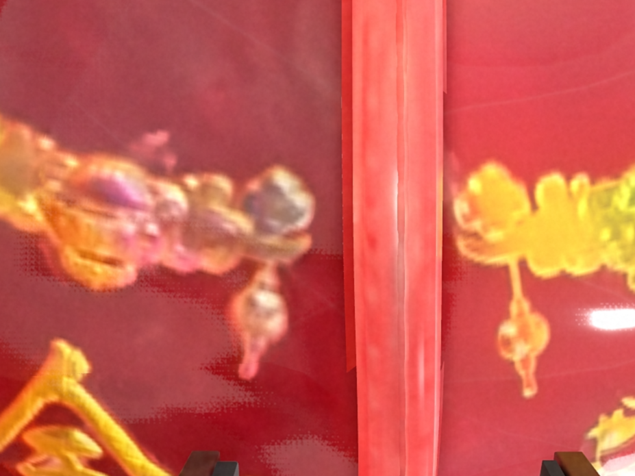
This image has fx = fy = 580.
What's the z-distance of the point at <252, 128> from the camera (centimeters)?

11.1 cm.

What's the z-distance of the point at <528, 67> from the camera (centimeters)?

10.7 cm.

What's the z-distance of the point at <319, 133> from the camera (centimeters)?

11.0 cm.

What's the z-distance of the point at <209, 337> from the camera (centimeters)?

11.9 cm.

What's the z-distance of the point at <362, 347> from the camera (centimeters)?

10.5 cm.

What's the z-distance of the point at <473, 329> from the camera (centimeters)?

11.2 cm.

